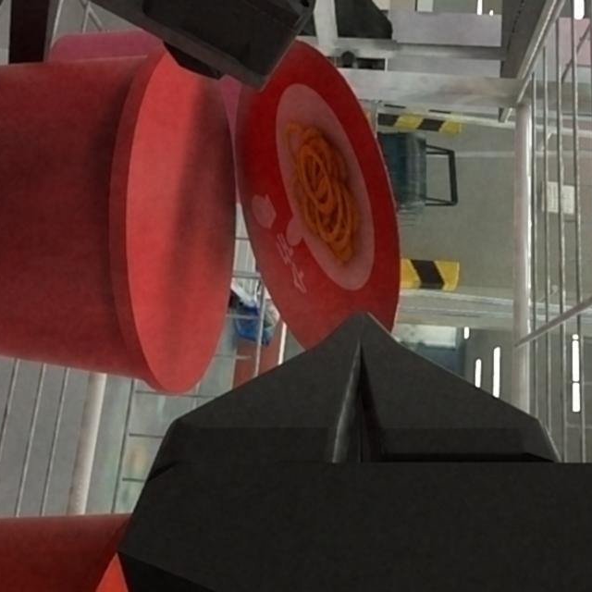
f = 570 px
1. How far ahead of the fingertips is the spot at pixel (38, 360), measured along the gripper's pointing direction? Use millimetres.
19 millimetres
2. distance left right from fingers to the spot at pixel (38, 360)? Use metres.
Left by 0.094 metres
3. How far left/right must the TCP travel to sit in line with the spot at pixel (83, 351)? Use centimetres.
Left by 7.4 centimetres
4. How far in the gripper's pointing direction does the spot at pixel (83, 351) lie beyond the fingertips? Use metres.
0.010 metres
